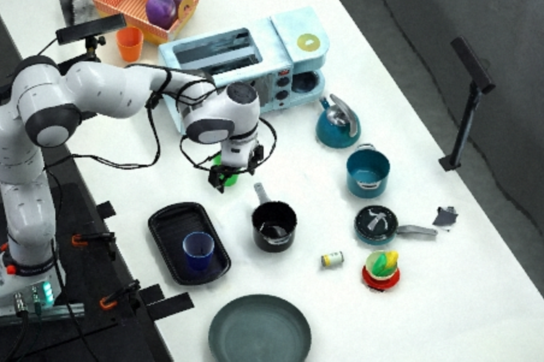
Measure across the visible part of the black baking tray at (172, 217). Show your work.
Real size ≈ 15.4 cm
Opposite edges: (162, 257), (215, 230)
Size in the image = √((215 − 162)² + (257 − 230)²) = 59 px
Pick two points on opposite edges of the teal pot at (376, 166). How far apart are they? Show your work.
Real size ≈ 11.0 cm
Opposite edges: (346, 169), (388, 172)
Size in the image = √((388 − 346)² + (172 − 169)²) = 42 px
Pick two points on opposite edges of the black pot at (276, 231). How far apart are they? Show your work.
Real size ≈ 11.6 cm
Opposite edges: (251, 218), (296, 218)
Size in the image = 296 − 251 = 45 px
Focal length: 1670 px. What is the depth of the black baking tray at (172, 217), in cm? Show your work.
Distance from the camera = focal length × real size ÷ size in the image = 1670 × 15.4 ÷ 59 = 435.9 cm
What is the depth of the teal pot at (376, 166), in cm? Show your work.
Distance from the camera = focal length × real size ÷ size in the image = 1670 × 11.0 ÷ 42 = 437.4 cm
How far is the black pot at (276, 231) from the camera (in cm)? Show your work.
Distance from the camera = focal length × real size ÷ size in the image = 1670 × 11.6 ÷ 45 = 430.5 cm
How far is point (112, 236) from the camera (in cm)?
419.0
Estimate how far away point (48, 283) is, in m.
3.98
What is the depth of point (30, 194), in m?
3.77
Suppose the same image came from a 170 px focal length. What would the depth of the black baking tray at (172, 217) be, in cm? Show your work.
Distance from the camera = focal length × real size ÷ size in the image = 170 × 15.4 ÷ 59 = 44.4 cm
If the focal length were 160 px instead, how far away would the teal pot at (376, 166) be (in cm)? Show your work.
Distance from the camera = focal length × real size ÷ size in the image = 160 × 11.0 ÷ 42 = 41.9 cm
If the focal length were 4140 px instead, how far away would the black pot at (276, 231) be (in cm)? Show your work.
Distance from the camera = focal length × real size ÷ size in the image = 4140 × 11.6 ÷ 45 = 1067.2 cm
